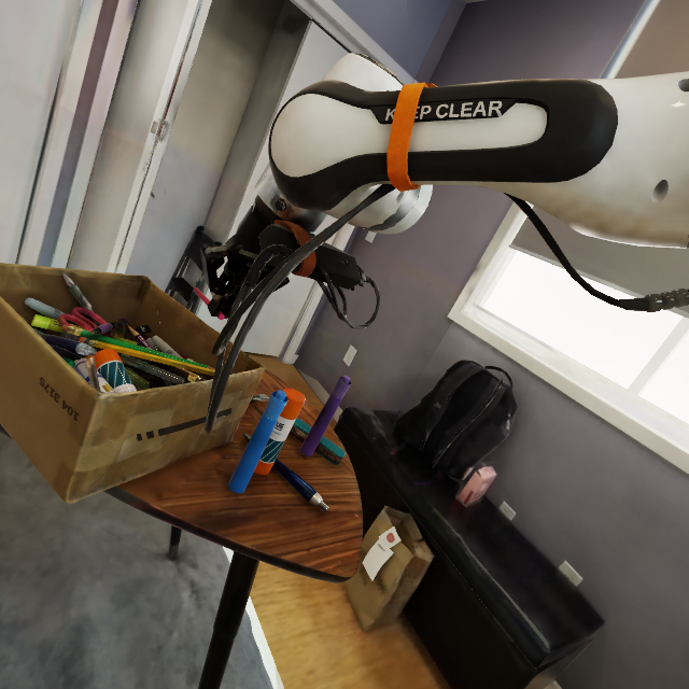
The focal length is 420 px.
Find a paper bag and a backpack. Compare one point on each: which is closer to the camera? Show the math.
Paper bag: at (399, 557), depth ≈ 146.2 cm
Backpack: at (449, 431), depth ≈ 188.7 cm
Depths: 146.2 < 188.7
Closer to the camera: paper bag
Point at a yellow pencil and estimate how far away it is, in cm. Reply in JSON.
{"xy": [143, 354], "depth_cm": 47.3}
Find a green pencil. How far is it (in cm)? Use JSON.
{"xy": [109, 340], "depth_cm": 46.8}
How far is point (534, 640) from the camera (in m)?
1.245
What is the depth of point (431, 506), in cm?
160.4
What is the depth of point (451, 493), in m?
1.750
